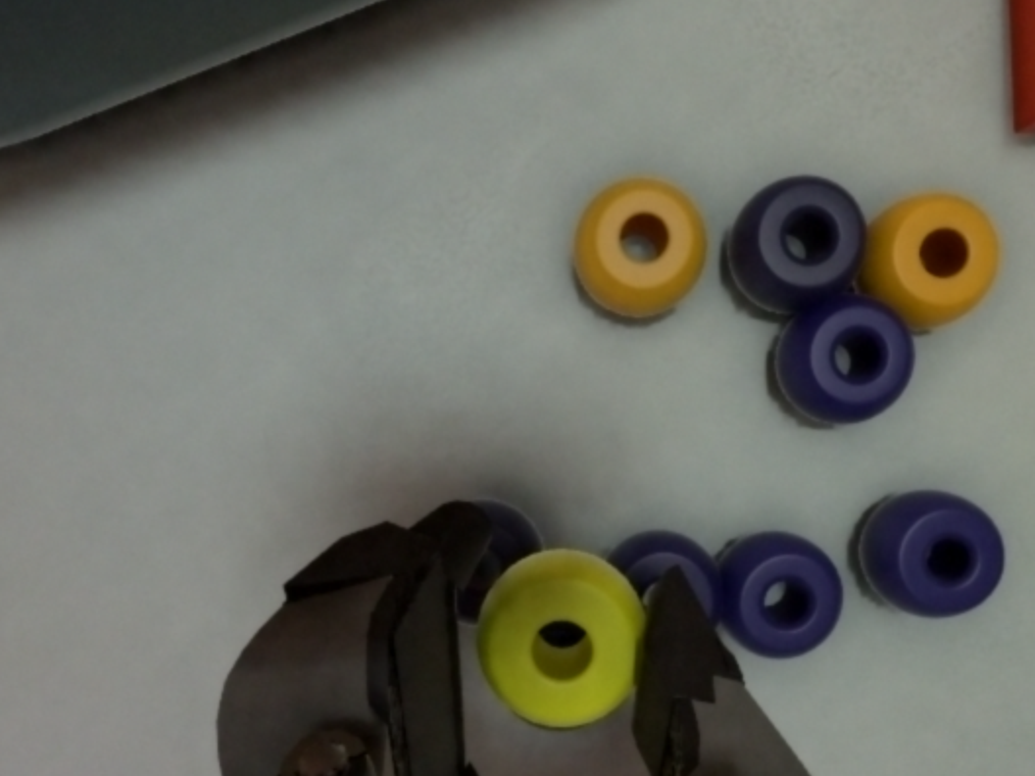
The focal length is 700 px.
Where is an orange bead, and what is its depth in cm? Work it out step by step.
Pixel: (612, 271)
Edge pixels: (617, 313), (662, 180)
Size in the image = √((662 − 617)² + (313 − 180)²) = 140 px
True size ≈ 3.1 cm
Depth = focal length × true size / size in the image = 700 × 3.1 / 140 = 15.5 cm
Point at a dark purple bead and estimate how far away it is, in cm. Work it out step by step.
Pixel: (800, 196)
Edge pixels: (768, 185), (825, 299)
Size in the image = √((825 − 768)² + (299 − 185)²) = 127 px
True size ≈ 2.9 cm
Depth = focal length × true size / size in the image = 700 × 2.9 / 127 = 16.0 cm
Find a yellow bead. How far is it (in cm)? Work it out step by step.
Pixel: (589, 584)
Edge pixels: (547, 724), (570, 550)
Size in the image = √((570 − 547)² + (724 − 550)²) = 176 px
True size ≈ 2.9 cm
Depth = focal length × true size / size in the image = 700 × 2.9 / 176 = 11.5 cm
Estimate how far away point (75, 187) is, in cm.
17.5
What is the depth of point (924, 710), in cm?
17.9
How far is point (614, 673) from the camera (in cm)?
11.6
